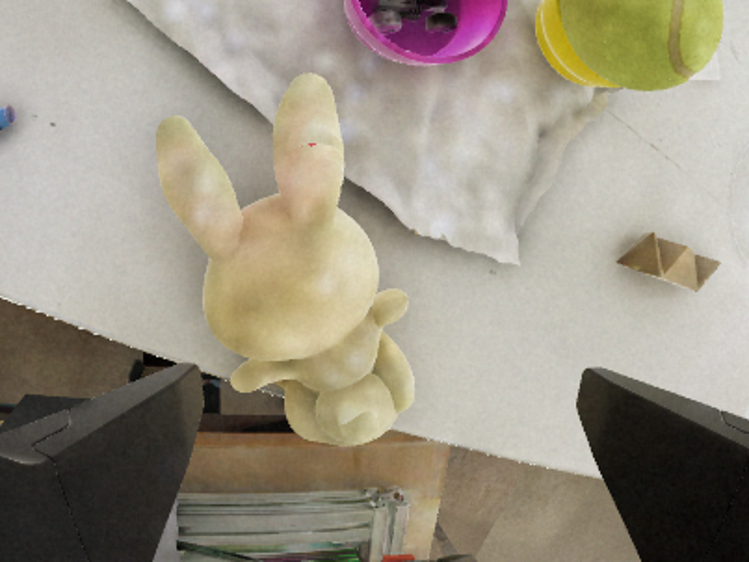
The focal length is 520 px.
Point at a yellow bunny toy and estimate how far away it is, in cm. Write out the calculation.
Position in the image: (344, 365)
Endpoints: (202, 301), (371, 244)
Apparent size = sqrt((371 - 202)^2 + (301 - 244)^2) = 178 px
True size: about 5.8 cm
Depth = focal length * true size / apparent size = 520 * 5.8 / 178 = 16.9 cm
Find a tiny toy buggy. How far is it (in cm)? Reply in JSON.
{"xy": [394, 12], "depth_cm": 16.5}
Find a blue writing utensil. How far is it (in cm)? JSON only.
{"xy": [2, 118], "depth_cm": 15.1}
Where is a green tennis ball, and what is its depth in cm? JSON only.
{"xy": [606, 2], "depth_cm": 14.1}
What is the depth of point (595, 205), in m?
0.242
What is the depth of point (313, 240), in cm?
15.7
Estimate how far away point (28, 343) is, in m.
1.120
